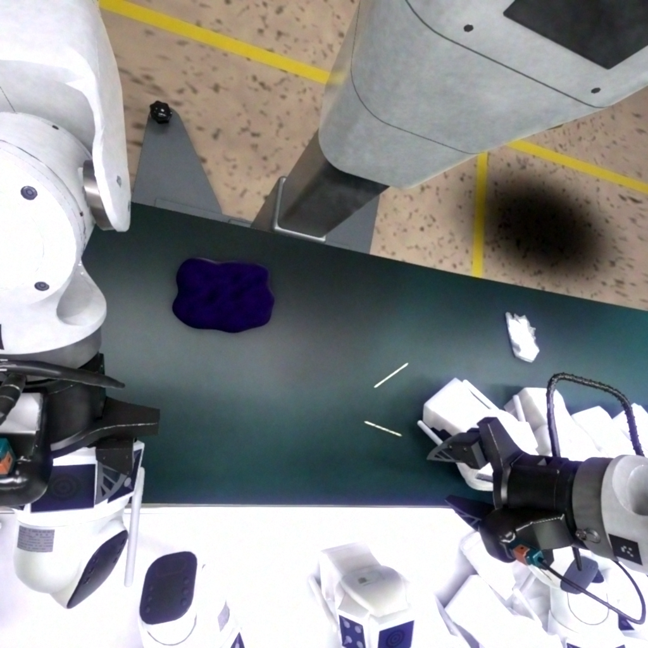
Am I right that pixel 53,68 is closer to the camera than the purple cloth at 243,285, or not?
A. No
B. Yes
B

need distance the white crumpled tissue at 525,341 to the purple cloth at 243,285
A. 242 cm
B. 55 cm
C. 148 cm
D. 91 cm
B

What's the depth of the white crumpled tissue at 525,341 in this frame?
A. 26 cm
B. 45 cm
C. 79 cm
C

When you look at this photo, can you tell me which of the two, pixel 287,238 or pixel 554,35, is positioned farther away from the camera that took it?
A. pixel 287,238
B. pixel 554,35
A

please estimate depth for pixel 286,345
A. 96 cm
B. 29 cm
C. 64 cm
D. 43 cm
C

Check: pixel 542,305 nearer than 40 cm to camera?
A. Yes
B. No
B

